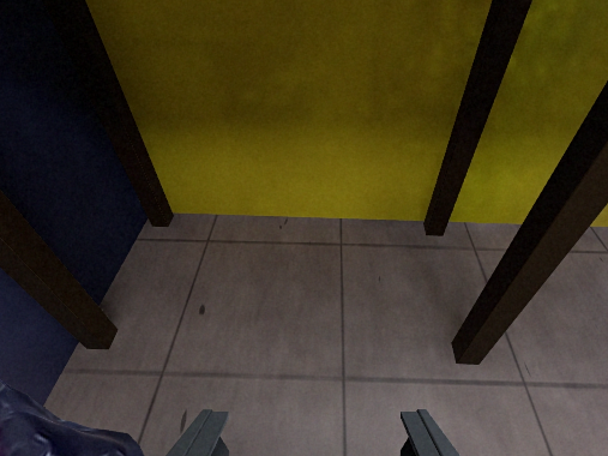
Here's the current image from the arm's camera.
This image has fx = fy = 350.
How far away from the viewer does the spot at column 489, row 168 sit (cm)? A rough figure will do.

Around 106 cm.

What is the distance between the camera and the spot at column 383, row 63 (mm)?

Its depth is about 879 mm.

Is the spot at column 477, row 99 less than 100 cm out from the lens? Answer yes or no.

yes

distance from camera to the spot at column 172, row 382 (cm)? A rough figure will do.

It's 85 cm away.

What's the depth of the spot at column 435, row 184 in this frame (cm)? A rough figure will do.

Depth: 109 cm.

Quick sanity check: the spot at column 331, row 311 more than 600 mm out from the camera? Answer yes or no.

yes

